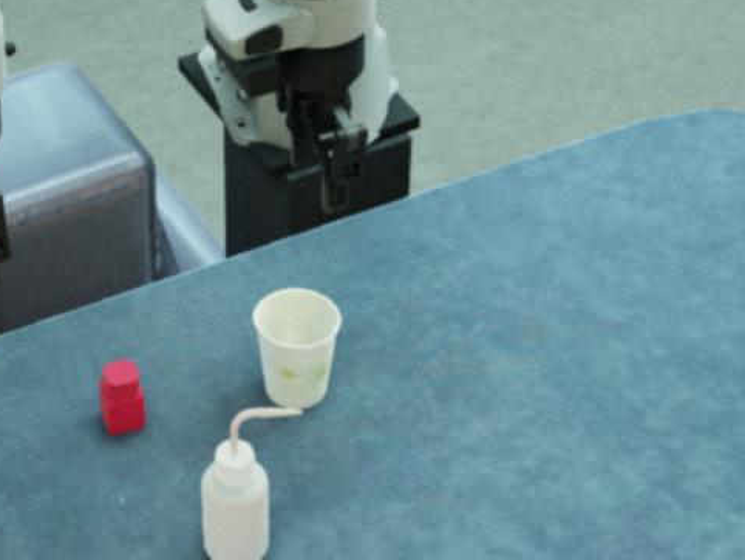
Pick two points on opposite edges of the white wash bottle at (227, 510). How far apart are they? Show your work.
True span ~ 5.2 cm
Edge pixels: (202, 510), (268, 510)
Apparent span = 268 - 202 = 66 px
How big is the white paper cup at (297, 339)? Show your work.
True span ~ 10.2 cm
Edge pixels: (297, 289), (297, 408)
Apparent span = 408 - 289 = 119 px
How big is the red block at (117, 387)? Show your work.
True span ~ 6.4 cm
Edge pixels: (112, 362), (128, 431)
Apparent span = sqrt((128 - 112)**2 + (431 - 362)**2) = 71 px
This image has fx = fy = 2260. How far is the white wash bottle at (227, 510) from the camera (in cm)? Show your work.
Depth = focal length * true span / apparent span = 2260 * 5.2 / 66 = 178.1 cm
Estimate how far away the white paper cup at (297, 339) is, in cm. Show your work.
Depth = focal length * true span / apparent span = 2260 * 10.2 / 119 = 193.7 cm
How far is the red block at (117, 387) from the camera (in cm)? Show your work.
Depth = focal length * true span / apparent span = 2260 * 6.4 / 71 = 203.7 cm
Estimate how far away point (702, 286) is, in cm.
208.6
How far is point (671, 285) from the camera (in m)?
2.088
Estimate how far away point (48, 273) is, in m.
2.200
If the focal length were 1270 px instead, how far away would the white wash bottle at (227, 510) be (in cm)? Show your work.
Depth = focal length * true span / apparent span = 1270 * 5.2 / 66 = 100.1 cm
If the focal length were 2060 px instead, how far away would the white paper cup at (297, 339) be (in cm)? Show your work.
Depth = focal length * true span / apparent span = 2060 * 10.2 / 119 = 176.6 cm
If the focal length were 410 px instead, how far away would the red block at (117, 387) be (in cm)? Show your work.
Depth = focal length * true span / apparent span = 410 * 6.4 / 71 = 37.0 cm
